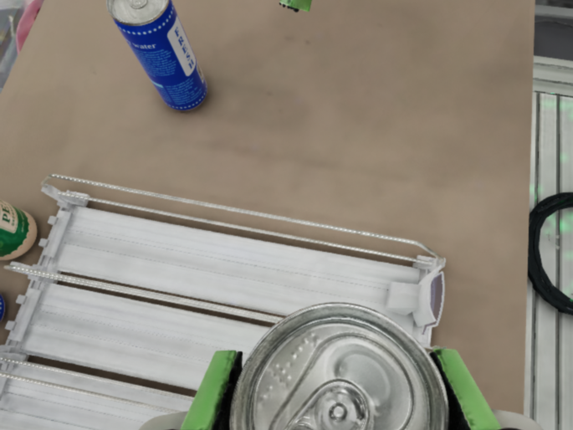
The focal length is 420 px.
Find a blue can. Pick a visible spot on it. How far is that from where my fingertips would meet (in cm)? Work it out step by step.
Where the fingertips would meet: at (334, 366), depth ≈ 14.2 cm
Blue can: at (171, 74), depth ≈ 40.4 cm
Forward = object depth - fingertip depth = 40.4 - 14.2 = 26.2 cm
Right of the fingertips ≈ -14.9 cm
Down from the fingertips ≈ -19.2 cm
Total distance = sqrt(forward^2 + right^2 + down^2) = sqrt(26.2^2 + (-14.9)^2 + (-19.2)^2) = 35.7 cm
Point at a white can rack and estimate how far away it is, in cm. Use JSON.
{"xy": [253, 268], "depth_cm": 40.4}
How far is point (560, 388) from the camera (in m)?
0.512
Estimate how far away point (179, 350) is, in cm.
38.2
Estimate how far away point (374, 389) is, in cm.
10.7
